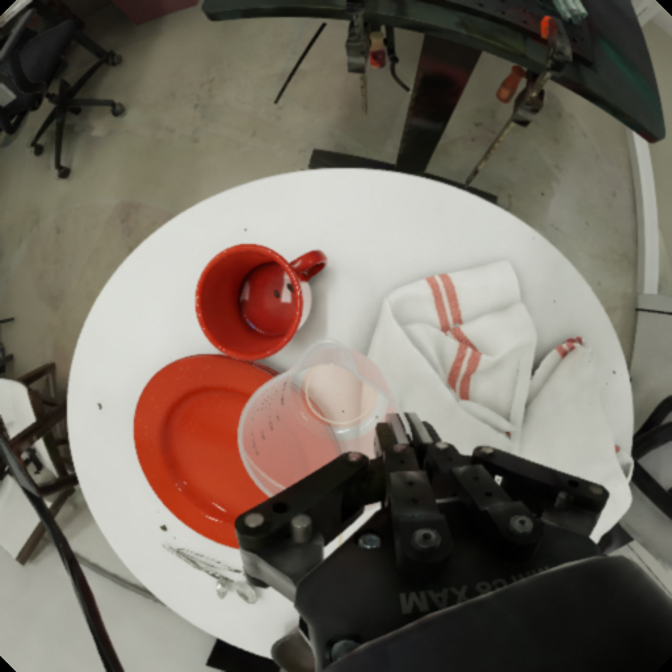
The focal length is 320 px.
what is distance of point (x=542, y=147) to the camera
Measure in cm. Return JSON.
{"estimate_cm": 89.9}
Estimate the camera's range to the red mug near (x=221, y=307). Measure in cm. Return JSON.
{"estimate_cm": 28.1}
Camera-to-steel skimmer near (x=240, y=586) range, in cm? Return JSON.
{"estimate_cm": 38.9}
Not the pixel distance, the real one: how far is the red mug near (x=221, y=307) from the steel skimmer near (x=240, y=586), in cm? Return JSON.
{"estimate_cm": 44.5}
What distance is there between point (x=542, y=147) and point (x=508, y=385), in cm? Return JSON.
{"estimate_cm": 116.6}
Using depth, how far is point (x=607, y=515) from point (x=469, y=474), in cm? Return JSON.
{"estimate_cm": 38.4}
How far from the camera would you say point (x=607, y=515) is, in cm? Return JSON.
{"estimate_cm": 25.3}
